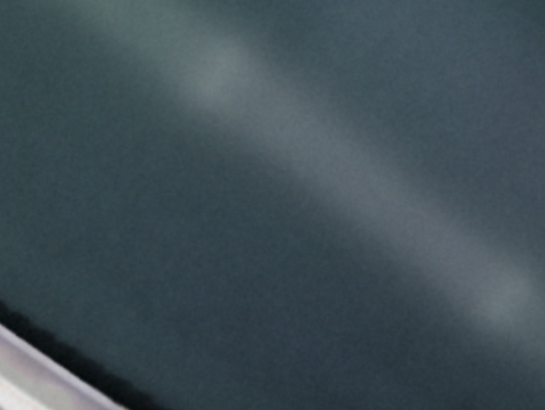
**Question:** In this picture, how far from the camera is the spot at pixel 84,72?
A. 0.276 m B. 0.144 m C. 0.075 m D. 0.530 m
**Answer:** B

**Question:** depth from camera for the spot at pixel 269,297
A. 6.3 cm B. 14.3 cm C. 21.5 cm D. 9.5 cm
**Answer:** B

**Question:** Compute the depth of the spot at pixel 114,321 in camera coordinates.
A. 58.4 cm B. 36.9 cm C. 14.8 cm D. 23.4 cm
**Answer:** C

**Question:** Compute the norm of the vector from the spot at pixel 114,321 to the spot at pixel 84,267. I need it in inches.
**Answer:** 0.4 in

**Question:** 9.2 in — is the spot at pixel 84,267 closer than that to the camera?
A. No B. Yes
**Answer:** B

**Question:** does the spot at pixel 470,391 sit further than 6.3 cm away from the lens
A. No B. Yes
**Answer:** B

